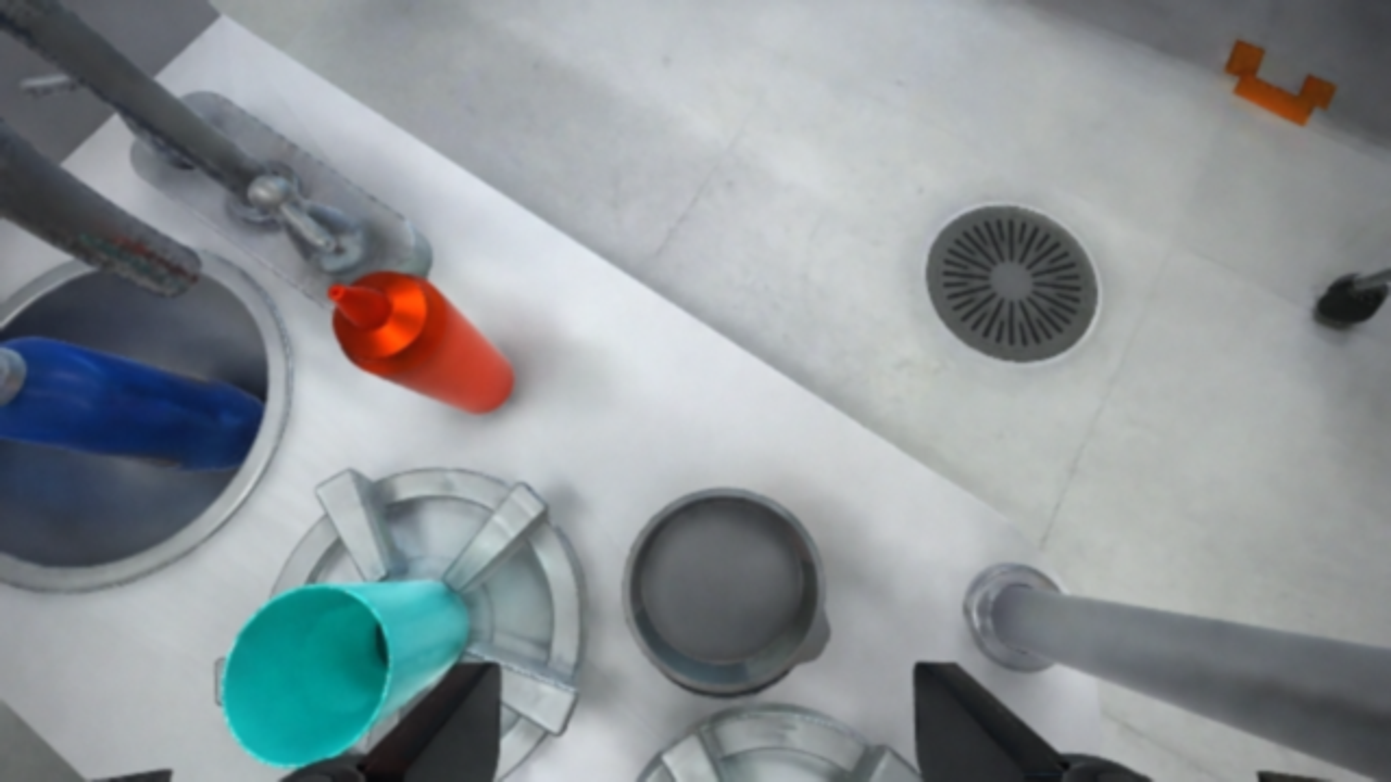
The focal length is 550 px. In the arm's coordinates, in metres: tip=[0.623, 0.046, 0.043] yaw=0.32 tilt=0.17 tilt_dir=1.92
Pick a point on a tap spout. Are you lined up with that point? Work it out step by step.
Tap spout: at (33, 179)
Where the gripper would land: (702, 626)
Gap right in the picture: about -0.164 m
Gap up in the picture: about 0.115 m
Picture right, in the arm's axes = (cos(yaw), sin(yaw)) = (cos(0.32), sin(0.32)) = (0.949, 0.315)
Picture up, in the arm's axes = (-sin(yaw), cos(yaw)) = (-0.315, 0.949)
Move = gap right * picture right + gap up * picture up = -0.164 * (0.949, 0.315) + 0.115 * (-0.315, 0.949) = (-0.192, 0.057) m
Target = tip + move = (0.623, 0.046) + (-0.192, 0.057) = (0.431, 0.103) m
Distance to move = sqrt((-0.192)^2 + 0.057^2) = 0.200 m
Lined up (within 0.02 m)? 0.200 >= 0.02, so no
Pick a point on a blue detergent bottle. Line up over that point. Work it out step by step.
Blue detergent bottle: at (144, 415)
Where the gripper would land: (702, 626)
Gap right in the picture: about -0.245 m
Gap up in the picture: about 0.079 m
Picture right, in the arm's axes = (cos(yaw), sin(yaw)) = (cos(0.32), sin(0.32)) = (0.949, 0.315)
Picture up, in the arm's axes = (-sin(yaw), cos(yaw)) = (-0.315, 0.949)
Move = gap right * picture right + gap up * picture up = -0.245 * (0.949, 0.315) + 0.079 * (-0.315, 0.949) = (-0.257, -0.002) m
Target = tip + move = (0.623, 0.046) + (-0.257, -0.002) = (0.366, 0.044) m
Distance to move = sqrt((-0.257)^2 + (-0.002)^2) = 0.257 m
Already lined up (within 0.02 m)? 0.257 >= 0.02, so no
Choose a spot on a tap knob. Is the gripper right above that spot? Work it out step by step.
Tap knob: at (344, 255)
Where the gripper would land: (702, 626)
Gap right in the picture: about -0.157 m
Gap up in the picture: about 0.148 m
Picture right, in the arm's axes = (cos(yaw), sin(yaw)) = (cos(0.32), sin(0.32)) = (0.949, 0.315)
Picture up, in the arm's axes = (-sin(yaw), cos(yaw)) = (-0.315, 0.949)
Move = gap right * picture right + gap up * picture up = -0.157 * (0.949, 0.315) + 0.148 * (-0.315, 0.949) = (-0.196, 0.091) m
Target = tip + move = (0.623, 0.046) + (-0.196, 0.091) = (0.427, 0.137) m
Distance to move = sqrt((-0.196)^2 + 0.091^2) = 0.216 m
Lined up (within 0.02 m)? 0.216 >= 0.02, so no
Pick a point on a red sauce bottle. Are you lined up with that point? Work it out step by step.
Red sauce bottle: at (394, 309)
Where the gripper would land: (702, 626)
Gap right in the picture: about -0.096 m
Gap up in the picture: about 0.098 m
Picture right, in the arm's axes = (cos(yaw), sin(yaw)) = (cos(0.32), sin(0.32)) = (0.949, 0.315)
Picture up, in the arm's axes = (-sin(yaw), cos(yaw)) = (-0.315, 0.949)
Move = gap right * picture right + gap up * picture up = -0.096 * (0.949, 0.315) + 0.098 * (-0.315, 0.949) = (-0.122, 0.063) m
Target = tip + move = (0.623, 0.046) + (-0.122, 0.063) = (0.501, 0.109) m
Distance to move = sqrt((-0.122)^2 + 0.063^2) = 0.137 m
Lined up (within 0.02 m)? 0.137 >= 0.02, so no
